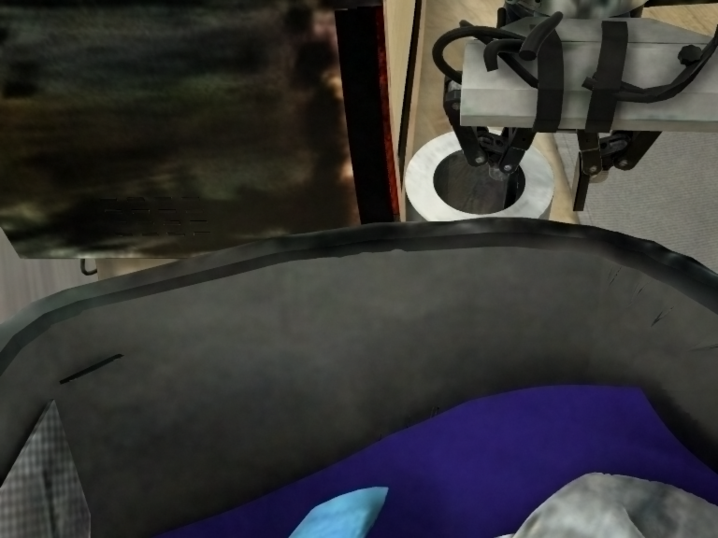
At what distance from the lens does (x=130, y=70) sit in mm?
580

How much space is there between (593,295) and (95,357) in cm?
22.2

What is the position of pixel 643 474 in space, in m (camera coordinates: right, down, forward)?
(0.121, 0.087, 0.375)

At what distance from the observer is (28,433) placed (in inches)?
14.92

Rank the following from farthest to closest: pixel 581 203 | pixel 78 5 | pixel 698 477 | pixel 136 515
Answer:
pixel 581 203 > pixel 78 5 > pixel 136 515 > pixel 698 477

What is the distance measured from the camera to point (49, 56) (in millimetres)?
575

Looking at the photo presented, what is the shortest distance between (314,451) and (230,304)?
13.5 centimetres

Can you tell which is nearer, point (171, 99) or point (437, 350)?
point (437, 350)

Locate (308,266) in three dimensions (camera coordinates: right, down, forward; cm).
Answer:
(-2.2, -0.1, 37.8)

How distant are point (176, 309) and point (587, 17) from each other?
0.244 metres

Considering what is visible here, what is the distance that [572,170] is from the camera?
0.795 m

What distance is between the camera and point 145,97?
598 mm

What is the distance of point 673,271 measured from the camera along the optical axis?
347 mm

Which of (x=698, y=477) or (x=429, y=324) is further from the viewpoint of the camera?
(x=429, y=324)

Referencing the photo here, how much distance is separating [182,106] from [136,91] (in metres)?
0.032

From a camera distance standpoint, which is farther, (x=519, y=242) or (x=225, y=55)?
(x=225, y=55)

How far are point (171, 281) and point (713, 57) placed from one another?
0.265 metres

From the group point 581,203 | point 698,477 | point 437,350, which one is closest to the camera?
point 698,477

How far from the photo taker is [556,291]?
39.5 cm

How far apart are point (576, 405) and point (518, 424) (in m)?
0.028

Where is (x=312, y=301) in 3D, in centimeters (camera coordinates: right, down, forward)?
(-2.1, 1.4, 39.4)

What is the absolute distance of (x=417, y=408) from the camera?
1.590ft

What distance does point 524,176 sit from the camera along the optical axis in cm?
59.3
